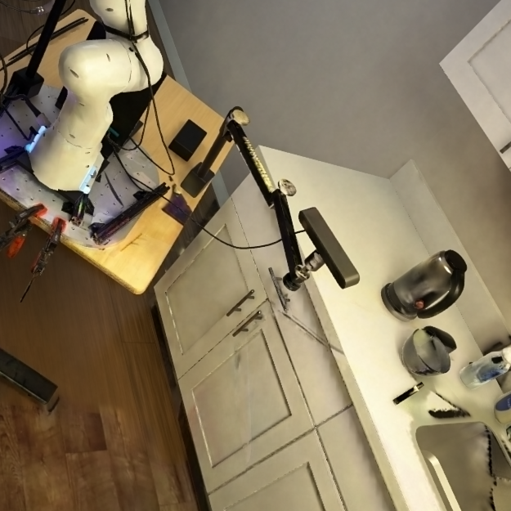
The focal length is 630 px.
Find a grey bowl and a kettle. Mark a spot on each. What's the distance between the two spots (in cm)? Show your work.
Grey bowl: pixel (419, 352), depth ~ 179.0 cm
Kettle: pixel (427, 282), depth ~ 176.8 cm
Offset across the image ~ 20.1 cm
Depth offset = 179.0 - 176.8 = 2.2 cm
Distance = sqrt(offset across the image**2 + depth offset**2) = sqrt(20.1**2 + 2.2**2) = 20.2 cm
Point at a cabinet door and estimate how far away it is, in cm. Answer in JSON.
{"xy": [197, 289], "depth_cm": 229.5}
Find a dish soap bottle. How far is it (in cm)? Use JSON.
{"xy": [505, 404], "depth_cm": 182.2}
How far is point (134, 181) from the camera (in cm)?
172.9
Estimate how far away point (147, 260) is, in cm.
160.6
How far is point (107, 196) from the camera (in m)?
1.64
